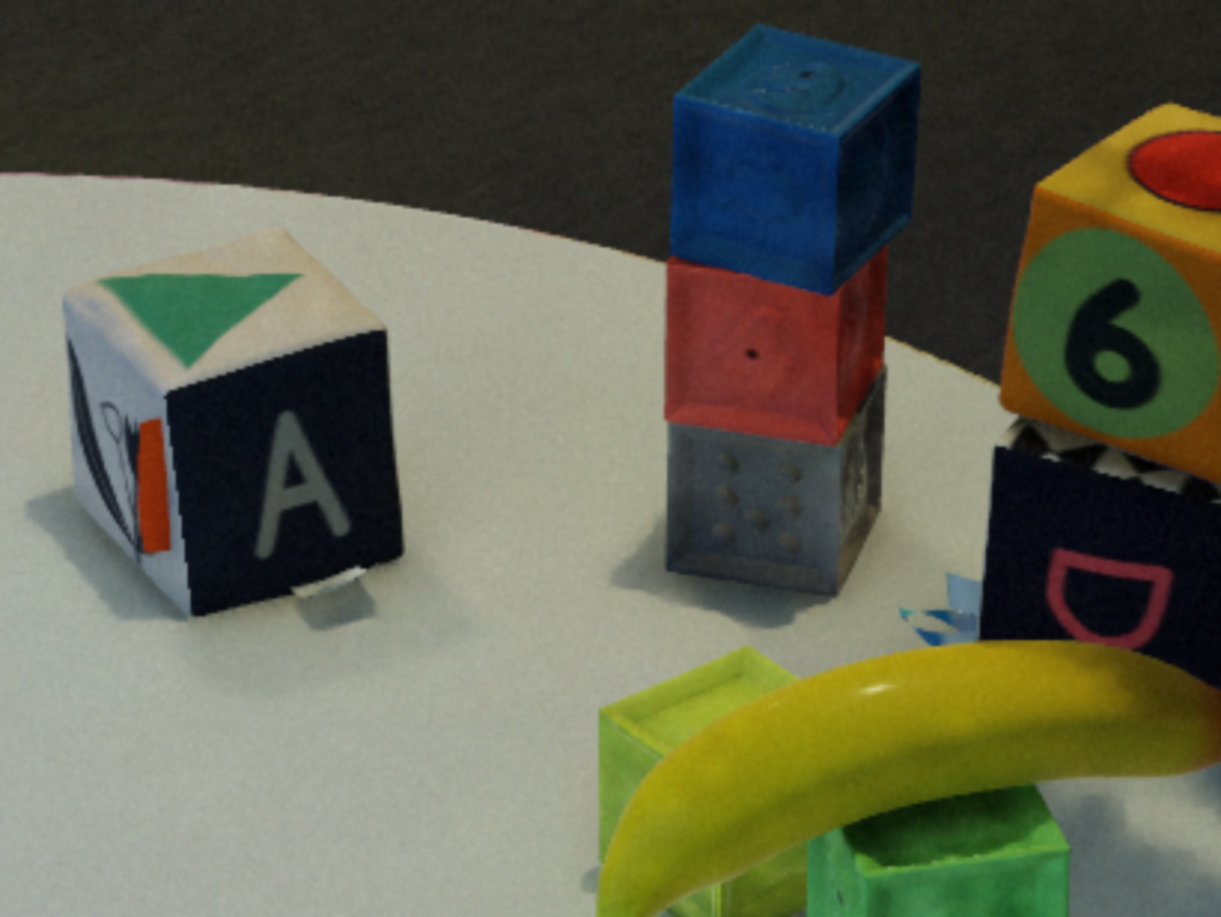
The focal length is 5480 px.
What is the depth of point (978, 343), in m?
3.29
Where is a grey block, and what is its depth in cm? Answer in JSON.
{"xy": [787, 537], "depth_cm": 166.2}
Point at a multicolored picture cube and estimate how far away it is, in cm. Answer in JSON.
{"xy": [1139, 251], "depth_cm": 153.0}
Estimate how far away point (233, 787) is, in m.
1.59
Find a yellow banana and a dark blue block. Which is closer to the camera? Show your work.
Yellow banana: at (665, 847), depth ≈ 135.9 cm
Dark blue block: at (763, 189), depth ≈ 159.6 cm
Comparison: 135.9 < 159.6
Answer: yellow banana
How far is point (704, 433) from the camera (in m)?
1.65
